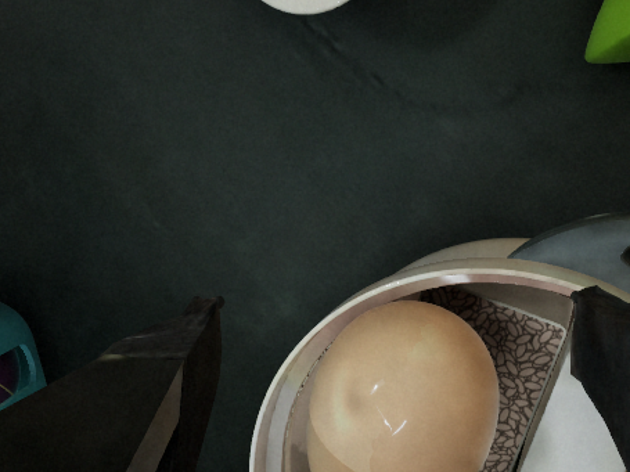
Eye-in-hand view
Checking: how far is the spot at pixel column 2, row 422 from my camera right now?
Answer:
9.3 centimeters.
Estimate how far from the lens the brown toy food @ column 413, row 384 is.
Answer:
19.2 centimeters.
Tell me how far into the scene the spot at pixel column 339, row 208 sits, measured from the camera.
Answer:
26.0 centimeters.
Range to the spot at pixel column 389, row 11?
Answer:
24.4 centimeters.
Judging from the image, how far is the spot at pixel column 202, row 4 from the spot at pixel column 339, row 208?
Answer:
6.9 centimeters.
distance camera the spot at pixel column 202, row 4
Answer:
26.0 centimeters.
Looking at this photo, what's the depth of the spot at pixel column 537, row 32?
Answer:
23.3 centimeters.
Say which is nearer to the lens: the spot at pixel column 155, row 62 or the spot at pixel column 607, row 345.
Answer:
The spot at pixel column 607, row 345.
